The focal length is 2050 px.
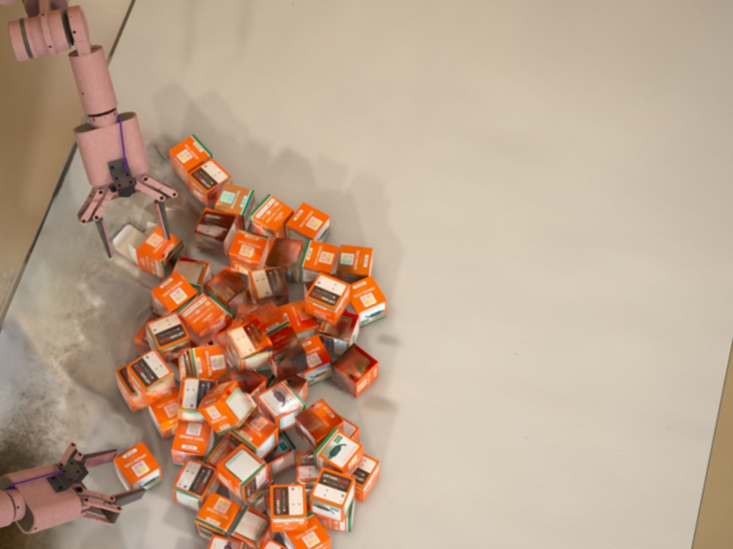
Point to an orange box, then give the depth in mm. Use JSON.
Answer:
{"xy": [136, 466], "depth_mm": 2871}

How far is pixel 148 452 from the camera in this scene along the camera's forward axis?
2882 millimetres

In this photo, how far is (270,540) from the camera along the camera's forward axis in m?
2.81

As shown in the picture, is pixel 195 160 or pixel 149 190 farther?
pixel 195 160

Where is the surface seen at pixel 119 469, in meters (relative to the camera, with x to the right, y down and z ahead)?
(-0.344, 0.272, 2.869)

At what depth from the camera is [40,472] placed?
2.78 meters

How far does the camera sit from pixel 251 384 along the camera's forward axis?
9.462 feet

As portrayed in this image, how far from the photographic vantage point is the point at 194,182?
312.4 cm

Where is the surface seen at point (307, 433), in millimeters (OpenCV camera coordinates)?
(-82, 222, 2858)

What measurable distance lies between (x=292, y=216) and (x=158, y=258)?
0.21 m

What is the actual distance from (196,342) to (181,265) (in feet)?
0.46

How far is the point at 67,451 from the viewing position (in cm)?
283.5

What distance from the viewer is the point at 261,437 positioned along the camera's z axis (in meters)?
2.84

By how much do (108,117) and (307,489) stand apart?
58.7 cm

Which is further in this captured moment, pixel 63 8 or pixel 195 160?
pixel 195 160

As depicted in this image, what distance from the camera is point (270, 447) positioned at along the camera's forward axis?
2.88 metres

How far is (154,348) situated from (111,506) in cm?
25.5
